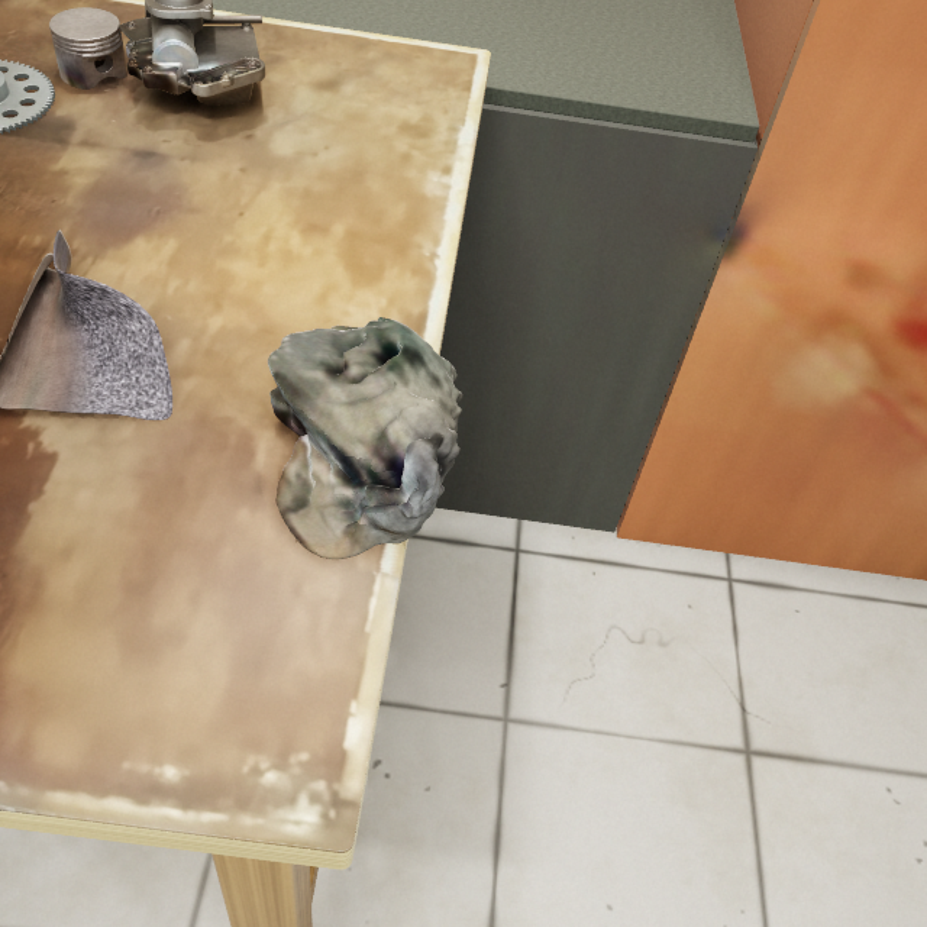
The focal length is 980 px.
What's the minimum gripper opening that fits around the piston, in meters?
approximately 0.052 m

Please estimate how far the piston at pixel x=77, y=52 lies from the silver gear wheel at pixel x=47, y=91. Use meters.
approximately 0.038 m

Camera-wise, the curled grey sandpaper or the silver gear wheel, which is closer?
the curled grey sandpaper

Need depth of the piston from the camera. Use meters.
approximately 0.739 m

